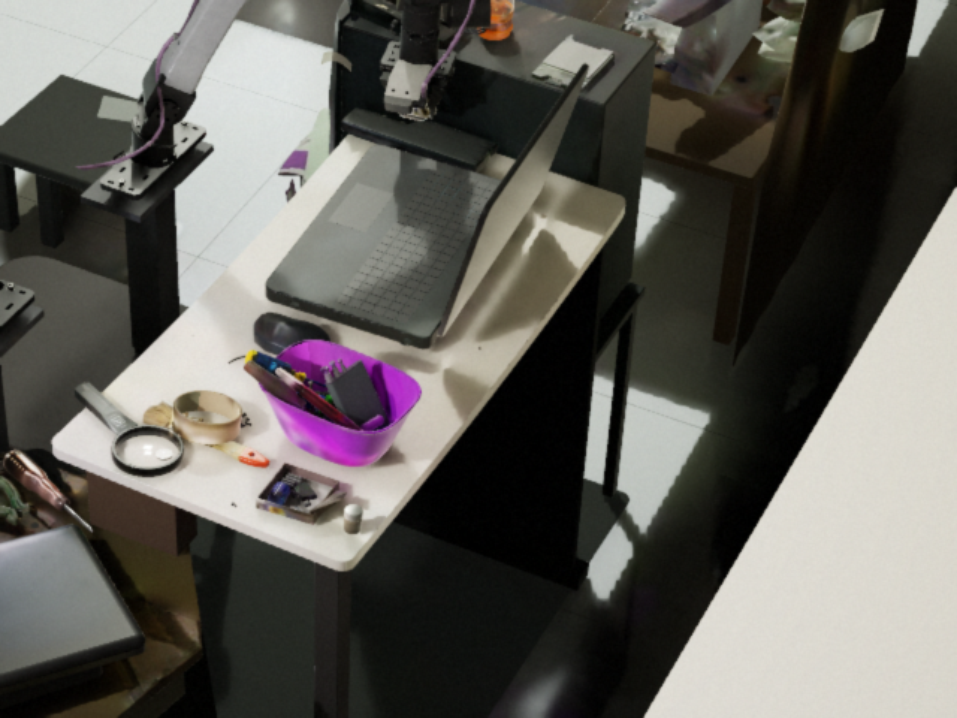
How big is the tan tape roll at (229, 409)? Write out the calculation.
Real size ≈ 9.0 cm
Edges: (172, 417), (241, 417)
Size in the image = 241 - 172 = 69 px
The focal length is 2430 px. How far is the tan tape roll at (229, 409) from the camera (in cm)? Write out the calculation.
Distance = focal length * real size / size in the image = 2430 * 9.0 / 69 = 317.0 cm
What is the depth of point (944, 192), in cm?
506.0
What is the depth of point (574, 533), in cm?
405.3
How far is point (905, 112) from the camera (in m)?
5.28
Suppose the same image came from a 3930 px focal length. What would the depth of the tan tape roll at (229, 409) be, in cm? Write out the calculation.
Distance = focal length * real size / size in the image = 3930 * 9.0 / 69 = 512.6 cm
